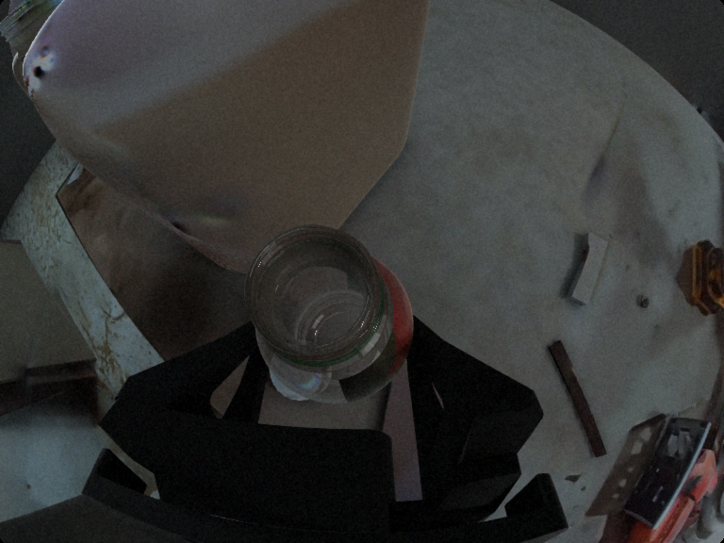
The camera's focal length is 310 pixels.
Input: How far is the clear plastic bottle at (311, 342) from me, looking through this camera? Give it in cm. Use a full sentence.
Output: From the viewpoint of this photo, the clear plastic bottle at (311, 342) is 23.6 cm away.
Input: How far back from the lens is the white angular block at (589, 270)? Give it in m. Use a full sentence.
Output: The white angular block at (589, 270) sits 0.292 m from the camera.
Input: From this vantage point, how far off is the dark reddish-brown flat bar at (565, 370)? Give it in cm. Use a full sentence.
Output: The dark reddish-brown flat bar at (565, 370) is at a depth of 27.2 cm.
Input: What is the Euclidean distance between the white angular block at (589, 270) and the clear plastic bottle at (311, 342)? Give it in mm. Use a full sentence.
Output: The Euclidean distance from the white angular block at (589, 270) to the clear plastic bottle at (311, 342) measures 314 mm.
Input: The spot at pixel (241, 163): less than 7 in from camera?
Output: Yes.
